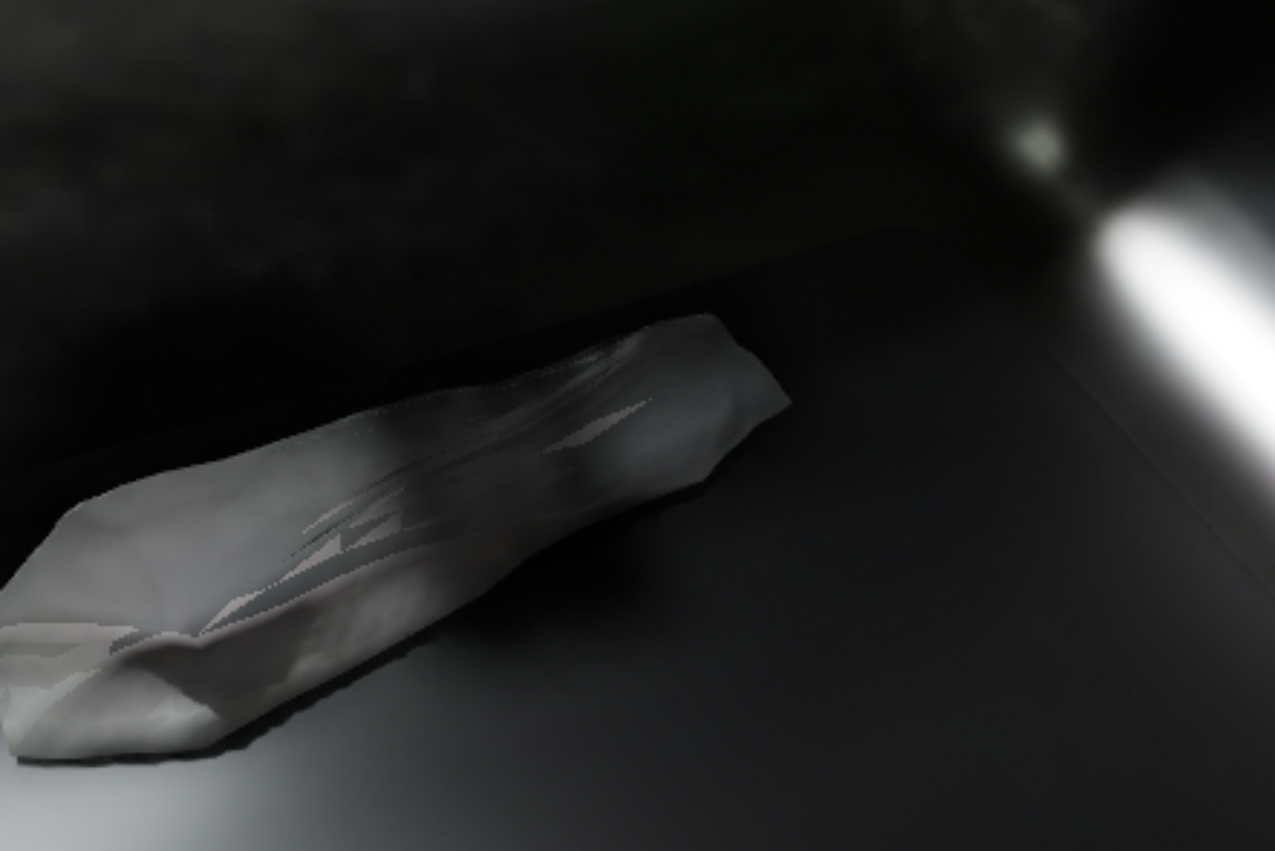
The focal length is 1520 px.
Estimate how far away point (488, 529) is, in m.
0.145
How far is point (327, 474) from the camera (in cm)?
13.7
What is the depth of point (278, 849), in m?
0.132
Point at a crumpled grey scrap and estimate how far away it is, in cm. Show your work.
Pixel: (183, 595)
Opposite edges: (346, 415), (418, 631)
Apparent size = √((418 − 346)² + (631 − 415)²) = 228 px
Real size ≈ 2.1 cm
Depth = focal length × real size / apparent size = 1520 × 2.1 / 228 = 14.0 cm
